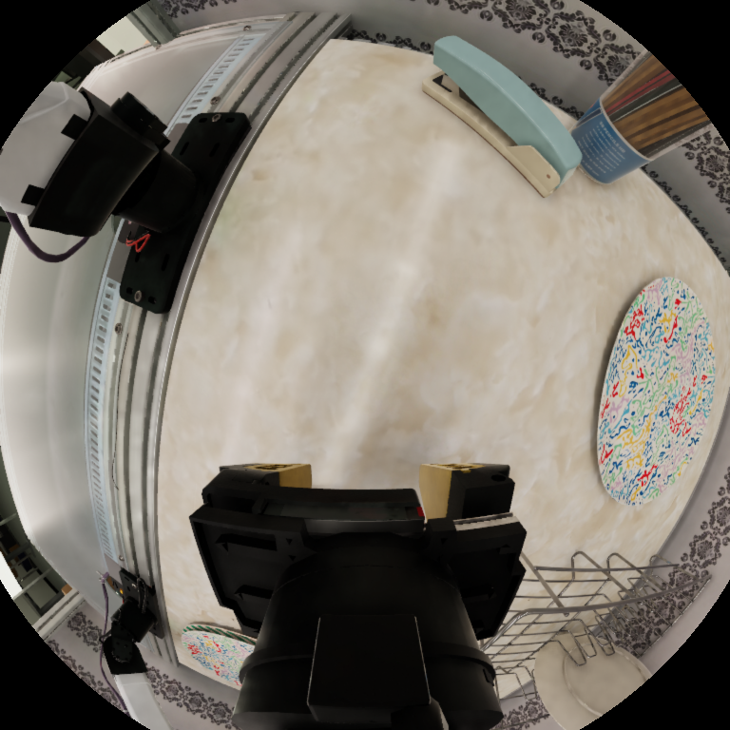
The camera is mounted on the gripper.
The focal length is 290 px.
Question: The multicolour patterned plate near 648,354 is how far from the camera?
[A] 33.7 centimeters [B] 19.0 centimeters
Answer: [B]

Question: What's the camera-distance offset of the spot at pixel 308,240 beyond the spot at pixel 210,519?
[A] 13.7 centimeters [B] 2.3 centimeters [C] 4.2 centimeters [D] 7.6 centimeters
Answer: [A]

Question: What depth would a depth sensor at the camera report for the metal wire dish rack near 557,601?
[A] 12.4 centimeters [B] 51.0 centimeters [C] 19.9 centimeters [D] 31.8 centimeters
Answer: [A]

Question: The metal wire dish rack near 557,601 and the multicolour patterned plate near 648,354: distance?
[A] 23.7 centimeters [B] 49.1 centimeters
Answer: [A]

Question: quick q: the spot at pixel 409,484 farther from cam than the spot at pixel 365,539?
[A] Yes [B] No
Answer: [A]

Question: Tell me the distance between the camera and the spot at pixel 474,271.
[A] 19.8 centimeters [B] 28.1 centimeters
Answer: [A]

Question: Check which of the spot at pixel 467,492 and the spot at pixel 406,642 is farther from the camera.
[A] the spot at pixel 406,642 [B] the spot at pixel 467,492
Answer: [B]

